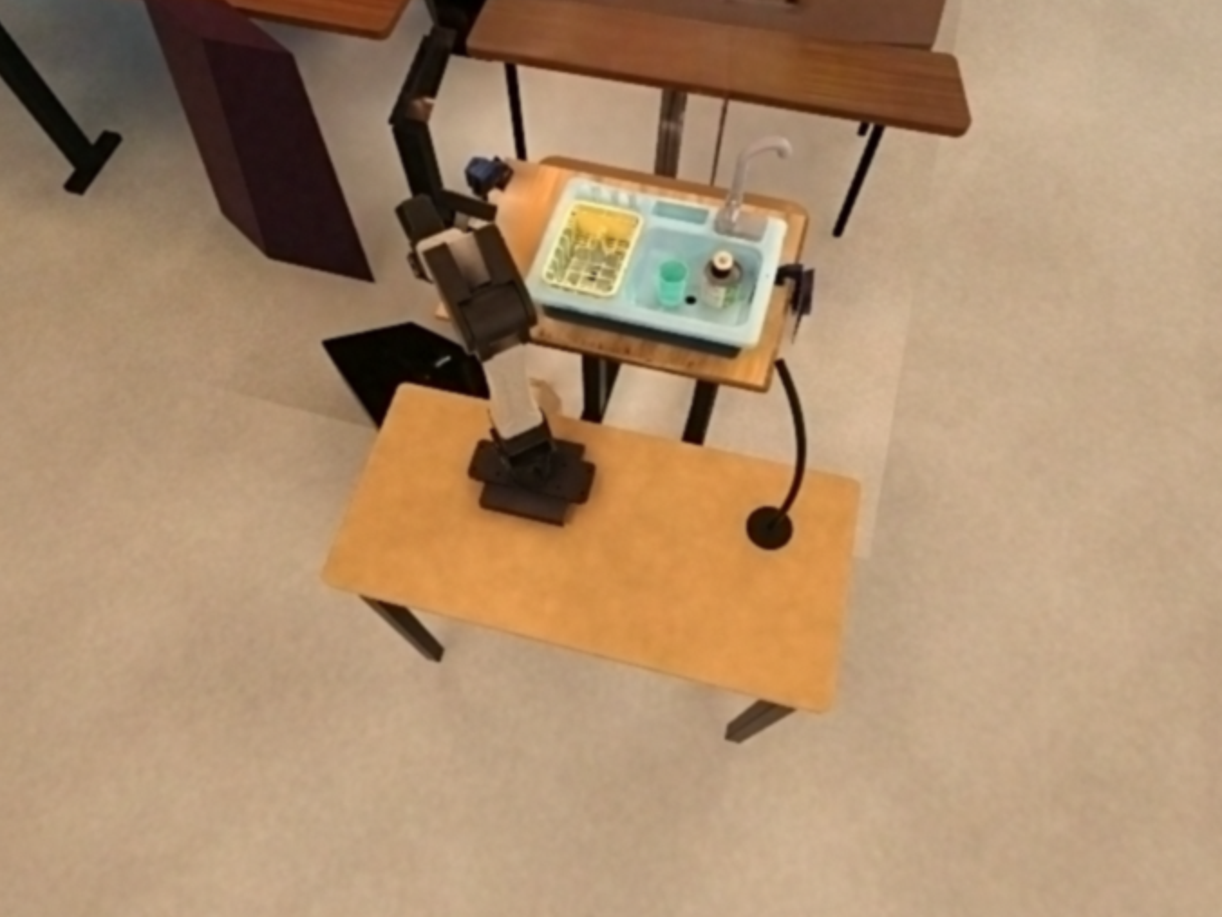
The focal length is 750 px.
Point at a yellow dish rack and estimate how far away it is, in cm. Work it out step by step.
Location: (595, 214)
Endpoints: (556, 235), (626, 262)
Size in pixels = √((626 − 556)² + (262 − 235)²) = 75 px
Actual size ≈ 13.1 cm
Depth = focal length × actual size ÷ size in pixels = 750 × 13.1 ÷ 75 = 131.0 cm
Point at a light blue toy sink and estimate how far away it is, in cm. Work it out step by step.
Location: (702, 232)
Endpoints: (540, 240), (771, 292)
Size in pixels = √((771 − 540)² + (292 − 240)²) = 237 px
Actual size ≈ 39.9 cm
Depth = focal length × actual size ÷ size in pixels = 750 × 39.9 ÷ 237 = 126.3 cm
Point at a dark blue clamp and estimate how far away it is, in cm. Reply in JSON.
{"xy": [479, 172], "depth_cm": 137.6}
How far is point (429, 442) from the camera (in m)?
1.280
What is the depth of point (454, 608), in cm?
116.4
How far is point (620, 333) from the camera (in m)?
1.306
